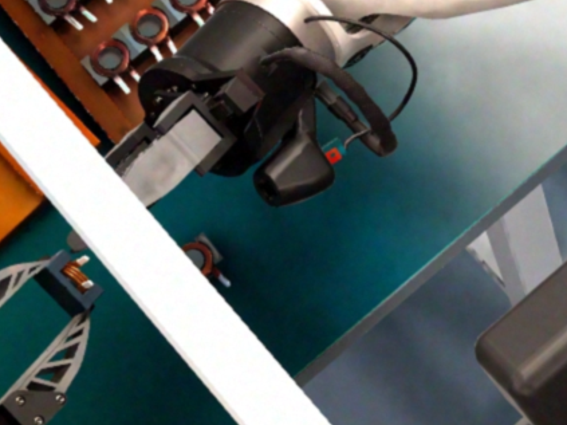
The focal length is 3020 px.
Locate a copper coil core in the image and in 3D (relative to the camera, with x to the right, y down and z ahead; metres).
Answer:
(77, 299), at (-0.113, 0.048, 1.654)

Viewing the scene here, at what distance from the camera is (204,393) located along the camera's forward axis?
1890 mm

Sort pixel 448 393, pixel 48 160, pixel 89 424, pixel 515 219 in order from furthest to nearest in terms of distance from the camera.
pixel 448 393 > pixel 515 219 > pixel 89 424 > pixel 48 160

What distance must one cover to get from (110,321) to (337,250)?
0.495 feet

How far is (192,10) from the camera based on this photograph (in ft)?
6.356

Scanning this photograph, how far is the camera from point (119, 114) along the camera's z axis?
1.930 metres

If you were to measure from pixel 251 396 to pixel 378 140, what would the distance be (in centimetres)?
71.5

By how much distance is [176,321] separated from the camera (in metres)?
1.069

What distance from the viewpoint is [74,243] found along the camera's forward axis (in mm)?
1688

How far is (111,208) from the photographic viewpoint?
1.085 m

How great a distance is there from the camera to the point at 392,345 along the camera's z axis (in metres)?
2.656

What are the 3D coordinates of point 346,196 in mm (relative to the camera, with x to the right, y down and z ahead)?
(40, -10, 1911)

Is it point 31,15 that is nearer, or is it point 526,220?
point 31,15

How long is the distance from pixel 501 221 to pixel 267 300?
304 mm

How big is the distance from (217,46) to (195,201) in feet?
0.780

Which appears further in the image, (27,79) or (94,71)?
(94,71)

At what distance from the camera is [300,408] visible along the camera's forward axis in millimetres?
1053

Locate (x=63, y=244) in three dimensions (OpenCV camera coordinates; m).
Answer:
(-0.141, 0.021, 1.933)
